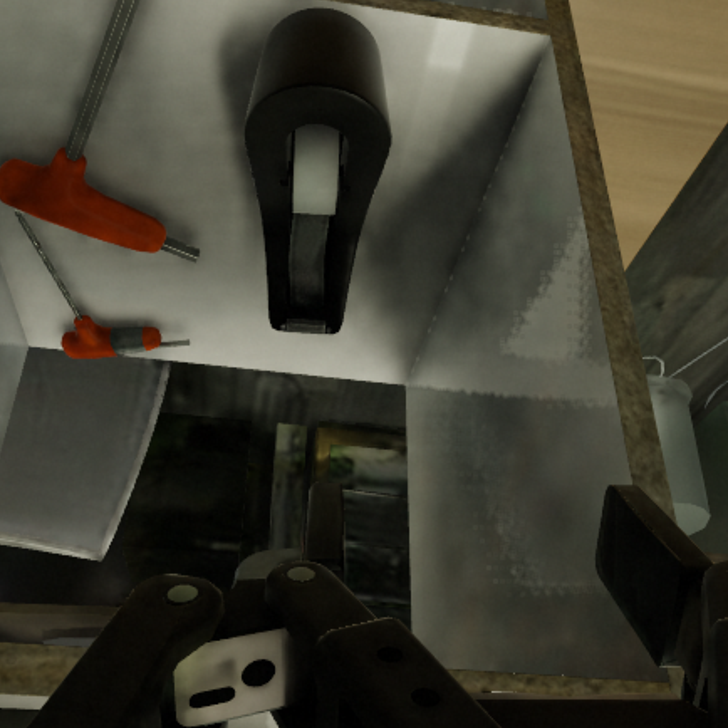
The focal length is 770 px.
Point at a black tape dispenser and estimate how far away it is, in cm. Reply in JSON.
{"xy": [314, 86], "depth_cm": 29.8}
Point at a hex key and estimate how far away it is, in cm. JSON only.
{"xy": [64, 198], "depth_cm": 41.5}
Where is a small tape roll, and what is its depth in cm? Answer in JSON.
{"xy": [312, 190], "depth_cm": 34.9}
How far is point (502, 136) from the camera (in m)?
0.397
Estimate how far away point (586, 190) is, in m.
0.302
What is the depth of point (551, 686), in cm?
20.5
